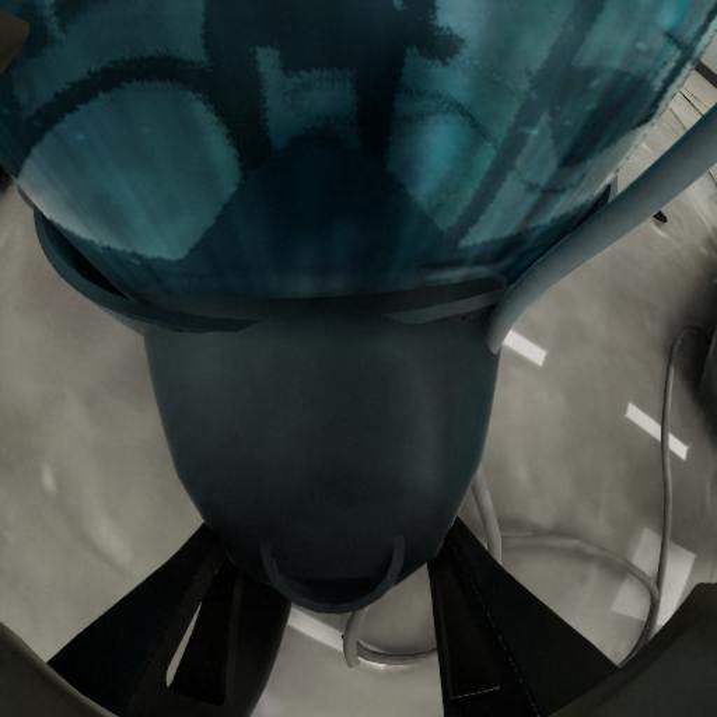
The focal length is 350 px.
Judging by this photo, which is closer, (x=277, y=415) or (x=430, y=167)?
(x=430, y=167)

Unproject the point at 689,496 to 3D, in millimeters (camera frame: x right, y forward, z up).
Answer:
(240, 157, -100)

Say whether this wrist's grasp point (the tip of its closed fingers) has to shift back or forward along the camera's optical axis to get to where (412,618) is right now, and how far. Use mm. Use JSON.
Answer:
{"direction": "forward", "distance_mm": 42}

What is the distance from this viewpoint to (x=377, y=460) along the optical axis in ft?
0.235

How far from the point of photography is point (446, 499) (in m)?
0.074

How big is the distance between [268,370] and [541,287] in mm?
62

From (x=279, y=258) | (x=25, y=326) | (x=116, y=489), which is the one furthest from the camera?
(x=25, y=326)

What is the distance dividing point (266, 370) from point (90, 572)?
0.186 meters

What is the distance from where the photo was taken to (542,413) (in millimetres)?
174

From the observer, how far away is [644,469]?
0.164 metres

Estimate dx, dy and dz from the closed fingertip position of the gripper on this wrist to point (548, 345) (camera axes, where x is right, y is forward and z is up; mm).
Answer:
(120, 91, 54)

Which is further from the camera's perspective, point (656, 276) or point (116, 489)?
point (656, 276)

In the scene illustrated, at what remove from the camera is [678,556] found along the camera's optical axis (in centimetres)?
14.3

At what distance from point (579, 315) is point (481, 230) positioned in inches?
6.81

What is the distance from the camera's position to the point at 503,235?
0.073 meters

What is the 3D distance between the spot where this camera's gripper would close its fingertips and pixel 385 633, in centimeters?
9.9

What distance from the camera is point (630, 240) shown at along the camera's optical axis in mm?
224

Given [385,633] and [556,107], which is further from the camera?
[385,633]

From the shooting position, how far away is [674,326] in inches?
7.86

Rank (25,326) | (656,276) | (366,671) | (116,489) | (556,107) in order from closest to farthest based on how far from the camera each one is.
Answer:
(556,107), (366,671), (116,489), (25,326), (656,276)

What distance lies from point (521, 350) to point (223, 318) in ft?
0.537

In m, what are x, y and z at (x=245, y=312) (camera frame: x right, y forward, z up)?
(-0.028, 0.082, 0.011)

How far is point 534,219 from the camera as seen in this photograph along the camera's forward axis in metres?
0.070

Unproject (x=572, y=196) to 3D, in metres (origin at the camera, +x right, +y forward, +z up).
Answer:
(0.051, 0.067, 0.039)

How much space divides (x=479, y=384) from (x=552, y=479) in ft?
0.410

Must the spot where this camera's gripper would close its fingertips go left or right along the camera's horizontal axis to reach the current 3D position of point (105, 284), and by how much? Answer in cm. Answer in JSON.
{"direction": "left", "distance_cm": 11.4}

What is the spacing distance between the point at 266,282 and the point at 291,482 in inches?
1.75
